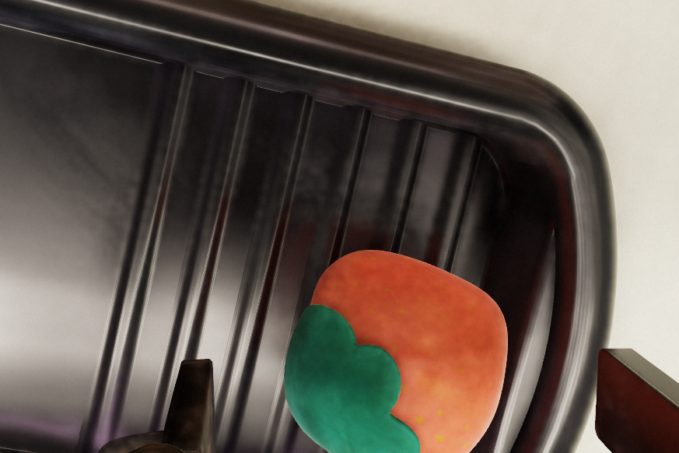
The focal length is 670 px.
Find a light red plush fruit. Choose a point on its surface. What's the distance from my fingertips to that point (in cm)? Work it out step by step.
Where the fingertips would meet: at (391, 369), depth ~ 16.4 cm
Light red plush fruit: at (344, 378), depth ~ 15.6 cm
Ahead = object depth - fingertip depth = 15.6 - 16.4 = -0.8 cm
Right of the fingertips ~ -1.3 cm
Down from the fingertips ~ 0.0 cm
Total distance = sqrt(ahead**2 + right**2 + down**2) = sqrt((-0.8)**2 + (-1.3)**2 + 0.0**2) = 1.5 cm
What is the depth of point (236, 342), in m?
0.19
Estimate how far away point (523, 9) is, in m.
0.20
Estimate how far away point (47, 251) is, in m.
0.19
